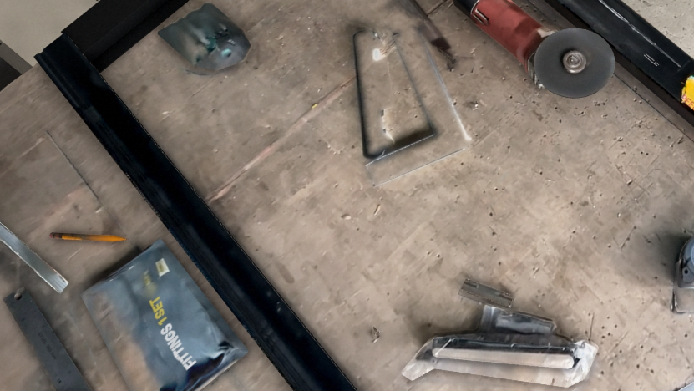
[request] Along the viewing direction, how far away is the red angle grinder at (546, 50)? Tell me briefly.
[reply] I'd estimate 997 mm.
[request] I want to know how far the large steel square at (58, 360) is from the camera. Tell me briefly.
[reply] 1059 mm from the camera.
[request] Along the viewing direction, how far away is the spot at (483, 3)? Tell me briefly.
[reply] About 1055 mm.
